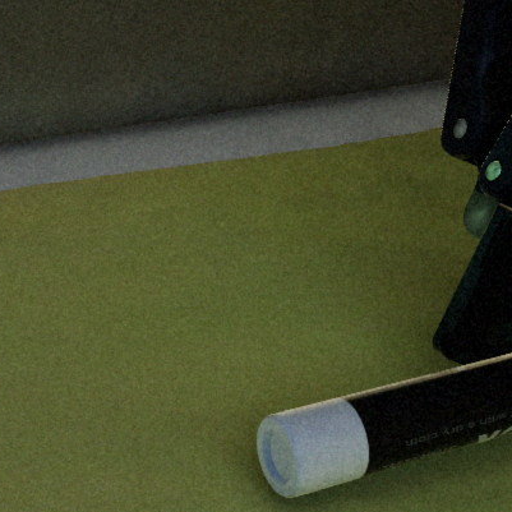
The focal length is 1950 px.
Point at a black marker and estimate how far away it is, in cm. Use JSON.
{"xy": [494, 393], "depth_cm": 43.4}
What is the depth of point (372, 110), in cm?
71.3
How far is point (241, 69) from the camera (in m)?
0.709
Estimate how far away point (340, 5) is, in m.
0.717
